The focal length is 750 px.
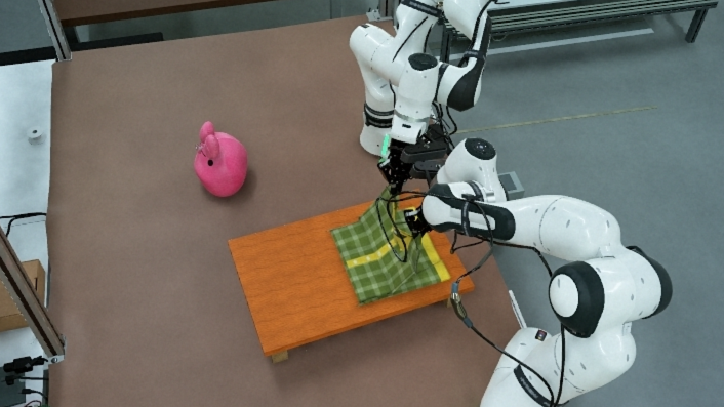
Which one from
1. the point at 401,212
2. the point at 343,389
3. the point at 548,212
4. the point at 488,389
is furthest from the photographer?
the point at 401,212

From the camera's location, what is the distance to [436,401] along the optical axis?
1817mm

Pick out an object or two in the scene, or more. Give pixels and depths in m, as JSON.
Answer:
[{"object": "wooden platform", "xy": [292, 270], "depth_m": 1.946}, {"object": "pink plush toy", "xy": [227, 168], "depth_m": 2.166}]

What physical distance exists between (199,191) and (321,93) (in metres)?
0.569

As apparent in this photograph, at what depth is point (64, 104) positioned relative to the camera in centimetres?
250.3

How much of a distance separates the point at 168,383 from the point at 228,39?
54.23 inches

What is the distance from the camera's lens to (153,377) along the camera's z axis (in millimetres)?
1851

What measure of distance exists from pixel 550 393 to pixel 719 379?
1701mm

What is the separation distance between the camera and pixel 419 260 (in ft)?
6.444

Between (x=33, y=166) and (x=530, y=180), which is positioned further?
(x=530, y=180)

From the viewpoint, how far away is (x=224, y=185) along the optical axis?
218.0 cm

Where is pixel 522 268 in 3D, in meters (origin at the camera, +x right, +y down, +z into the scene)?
(0.645, 0.260, 3.005)

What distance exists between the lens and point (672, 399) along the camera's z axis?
2635 millimetres

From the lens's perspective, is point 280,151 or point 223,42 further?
point 223,42

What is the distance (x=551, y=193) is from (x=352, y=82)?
3.799 feet

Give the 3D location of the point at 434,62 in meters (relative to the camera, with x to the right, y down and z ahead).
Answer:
(0.166, -0.324, 1.719)

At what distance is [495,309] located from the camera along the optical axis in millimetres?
1993

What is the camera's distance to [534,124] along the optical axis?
3.562 metres
